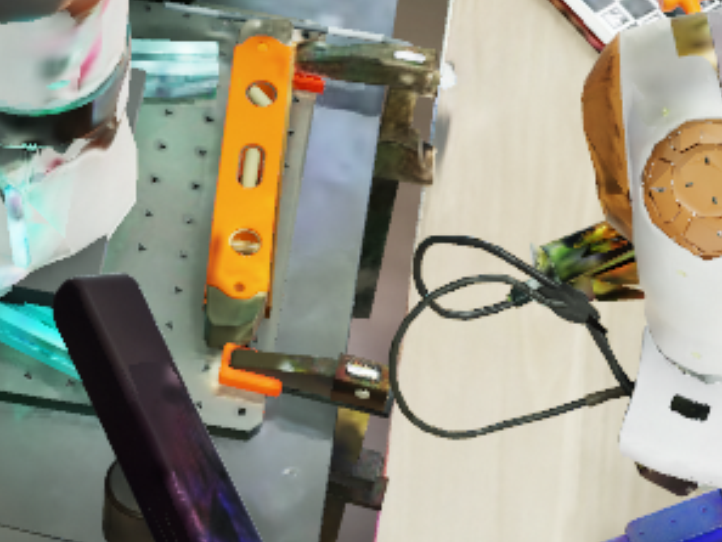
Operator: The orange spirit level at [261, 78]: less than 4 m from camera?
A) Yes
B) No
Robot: A
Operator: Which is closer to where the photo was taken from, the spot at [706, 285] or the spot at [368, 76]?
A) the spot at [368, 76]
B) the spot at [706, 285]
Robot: B
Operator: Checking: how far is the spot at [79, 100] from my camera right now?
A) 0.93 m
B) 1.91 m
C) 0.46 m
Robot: B
